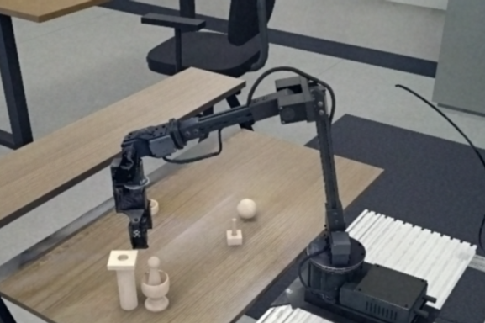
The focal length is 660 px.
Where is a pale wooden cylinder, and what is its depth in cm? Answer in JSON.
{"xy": [122, 276], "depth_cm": 109.2}
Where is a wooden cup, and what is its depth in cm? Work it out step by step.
Position in the image: (158, 294)
Opposite edges: (142, 291), (168, 291)
Size in pixels = 168 − 142 = 26 px
Physical size ≈ 4.3 cm
Depth = focal length × physical size ÷ size in pixels = 660 × 4.3 ÷ 26 = 109.2 cm
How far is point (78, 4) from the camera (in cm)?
273.2
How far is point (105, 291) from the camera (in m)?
1.17
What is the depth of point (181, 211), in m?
1.40
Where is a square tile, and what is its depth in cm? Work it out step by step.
Position in the image: (131, 256)
Opposite edges: (108, 260), (136, 260)
Size in pixels = 136 − 108 = 28 px
Physical size ≈ 4.6 cm
Depth = focal length × physical size ÷ size in pixels = 660 × 4.6 ÷ 28 = 108.4 cm
